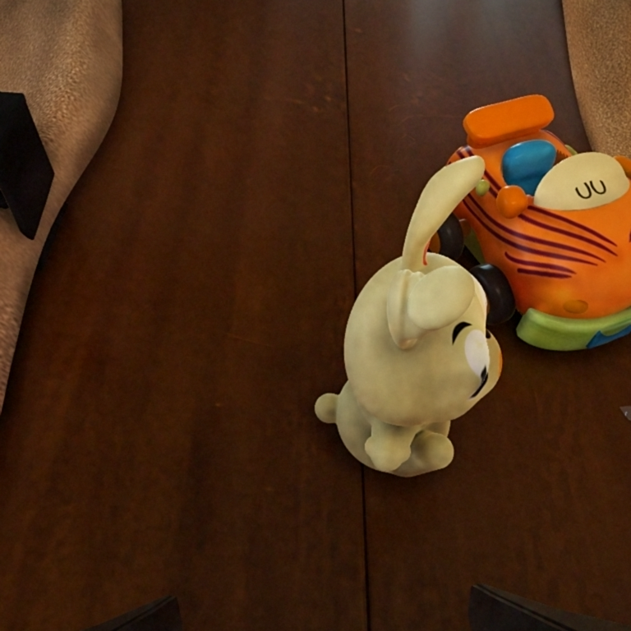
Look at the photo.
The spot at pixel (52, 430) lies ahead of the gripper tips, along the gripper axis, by 11 centimetres.
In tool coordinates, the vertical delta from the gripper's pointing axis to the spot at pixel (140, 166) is 5 centimetres up.
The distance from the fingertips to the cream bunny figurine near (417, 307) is 8 centimetres.
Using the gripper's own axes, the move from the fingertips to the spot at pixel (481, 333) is 5 centimetres to the right, 5 centimetres up and 5 centimetres forward.
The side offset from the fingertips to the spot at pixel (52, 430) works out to 11 centimetres to the left.
